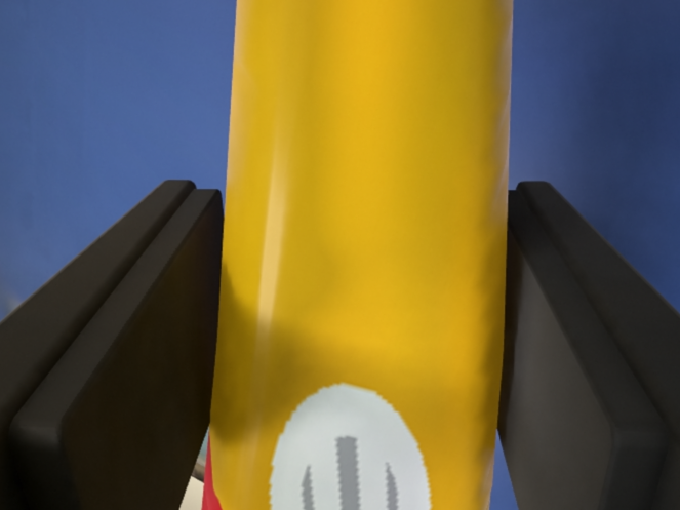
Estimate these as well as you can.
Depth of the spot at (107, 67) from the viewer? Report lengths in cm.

16.1 cm or so.

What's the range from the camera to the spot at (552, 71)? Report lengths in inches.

Depth: 4.6 in.

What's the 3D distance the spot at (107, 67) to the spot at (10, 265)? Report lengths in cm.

It's about 8.9 cm.

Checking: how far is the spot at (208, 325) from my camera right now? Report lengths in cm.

Approximately 6.6 cm.

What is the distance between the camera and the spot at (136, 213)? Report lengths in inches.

Roughly 2.4 in.

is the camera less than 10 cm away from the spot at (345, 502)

yes

